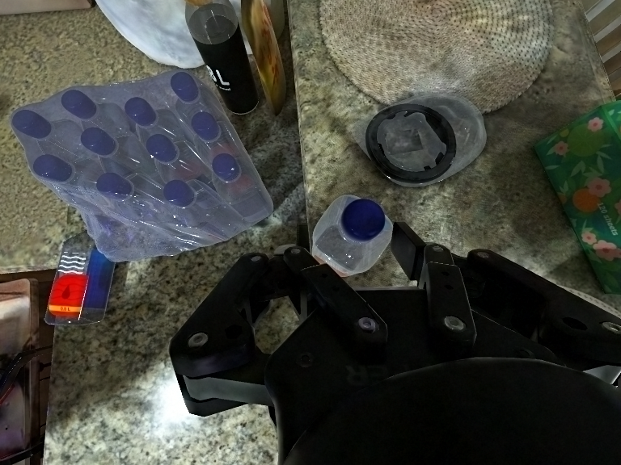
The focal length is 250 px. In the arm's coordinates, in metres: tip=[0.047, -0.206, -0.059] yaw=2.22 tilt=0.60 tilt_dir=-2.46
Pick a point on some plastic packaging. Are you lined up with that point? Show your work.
Plastic packaging: pixel (436, 131)
Going straight down, the gripper lands at: (344, 238)
Error right in the picture ≈ 0.157 m
Error up in the picture ≈ 0.175 m
Picture right, in the arm's axes = (cos(yaw), sin(yaw)) = (cos(2.22), sin(2.22)) = (-0.605, 0.797)
Picture up, in the arm's axes = (-sin(yaw), cos(yaw)) = (-0.797, -0.605)
Move = error right × picture right + error up × picture up = 0.157 × (-0.605, 0.797) + 0.175 × (-0.797, -0.605) = (-0.234, 0.019) m
Target = tip + move = (0.047, -0.206) + (-0.234, 0.019) = (-0.187, -0.187) m
Distance to move = √((-0.234)² + 0.019²) = 0.235 m
Lined up (within 0.02 m)? 0.235 ≥ 0.02, so no
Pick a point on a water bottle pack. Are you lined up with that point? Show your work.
Water bottle pack: pixel (206, 228)
Going straight down, the gripper lands at: (344, 238)
Error right in the picture ≈ -0.176 m
Error up in the picture ≈ 0.047 m
Picture right, in the arm's axes = (cos(yaw), sin(yaw)) = (cos(2.22), sin(2.22)) = (-0.605, 0.797)
Picture up, in the arm's axes = (-sin(yaw), cos(yaw)) = (-0.797, -0.605)
Move = error right × picture right + error up × picture up = -0.176 × (-0.605, 0.797) + 0.047 × (-0.797, -0.605) = (0.069, -0.169) m
Target = tip + move = (0.047, -0.206) + (0.069, -0.169) = (0.116, -0.375) m
Distance to move = √(0.069² + (-0.169)²) = 0.183 m
Lined up (within 0.02 m)? 0.183 ≥ 0.02, so no
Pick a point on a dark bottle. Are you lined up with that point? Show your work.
Dark bottle: pixel (210, 29)
Going straight down, the gripper lands at: (344, 238)
Error right in the picture ≈ -0.157 m
Error up in the picture ≈ 0.311 m
Picture right, in the arm's axes = (cos(yaw), sin(yaw)) = (cos(2.22), sin(2.22)) = (-0.605, 0.797)
Picture up, in the arm's axes = (-sin(yaw), cos(yaw)) = (-0.797, -0.605)
Move = error right × picture right + error up × picture up = -0.157 × (-0.605, 0.797) + 0.311 × (-0.797, -0.605) = (-0.153, -0.313) m
Target = tip + move = (0.047, -0.206) + (-0.153, -0.313) = (-0.106, -0.519) m
Distance to move = √((-0.153)² + (-0.313)²) = 0.348 m
Lined up (within 0.02 m)? 0.348 ≥ 0.02, so no
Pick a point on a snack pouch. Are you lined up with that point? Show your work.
Snack pouch: pixel (270, 62)
Going straight down, the gripper lands at: (344, 238)
Error right in the picture ≈ -0.087 m
Error up in the picture ≈ 0.329 m
Picture right, in the arm's axes = (cos(yaw), sin(yaw)) = (cos(2.22), sin(2.22)) = (-0.605, 0.797)
Picture up, in the arm's axes = (-sin(yaw), cos(yaw)) = (-0.797, -0.605)
Move = error right × picture right + error up × picture up = -0.087 × (-0.605, 0.797) + 0.329 × (-0.797, -0.605) = (-0.210, -0.268) m
Target = tip + move = (0.047, -0.206) + (-0.210, -0.268) = (-0.163, -0.474) m
Distance to move = √((-0.210)² + (-0.268)²) = 0.340 m
Lined up (within 0.02 m)? 0.340 ≥ 0.02, so no
